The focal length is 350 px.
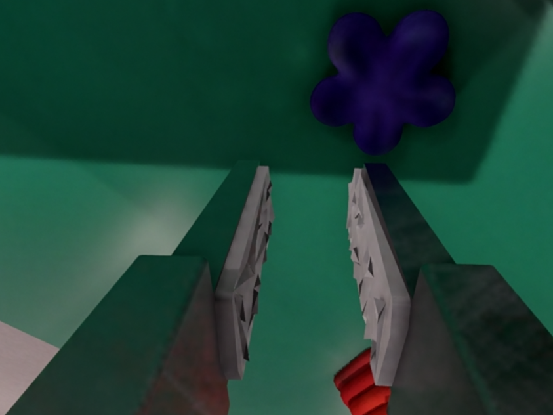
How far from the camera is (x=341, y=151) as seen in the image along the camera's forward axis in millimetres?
96

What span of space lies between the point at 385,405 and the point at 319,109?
4.91 inches

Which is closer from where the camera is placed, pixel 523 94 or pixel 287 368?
pixel 523 94

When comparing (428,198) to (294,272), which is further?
(294,272)

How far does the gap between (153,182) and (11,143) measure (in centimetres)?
4.3

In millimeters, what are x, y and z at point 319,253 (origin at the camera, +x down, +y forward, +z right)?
(16, 120, 15)

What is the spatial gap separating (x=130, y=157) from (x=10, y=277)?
0.097 meters

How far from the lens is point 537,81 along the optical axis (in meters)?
0.077

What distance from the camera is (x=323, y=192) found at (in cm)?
10.4

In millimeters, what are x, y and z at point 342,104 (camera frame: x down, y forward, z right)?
(-24, 82, 16)

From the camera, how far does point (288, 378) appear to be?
0.577 feet

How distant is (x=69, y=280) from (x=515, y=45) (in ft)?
0.563

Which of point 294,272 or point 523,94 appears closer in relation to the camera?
point 523,94

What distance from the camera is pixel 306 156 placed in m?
0.098

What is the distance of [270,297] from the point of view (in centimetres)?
13.8

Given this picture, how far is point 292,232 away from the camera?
11.6 cm

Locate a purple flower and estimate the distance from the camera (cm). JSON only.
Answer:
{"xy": [395, 96], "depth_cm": 7.8}

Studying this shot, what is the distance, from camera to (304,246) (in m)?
0.119
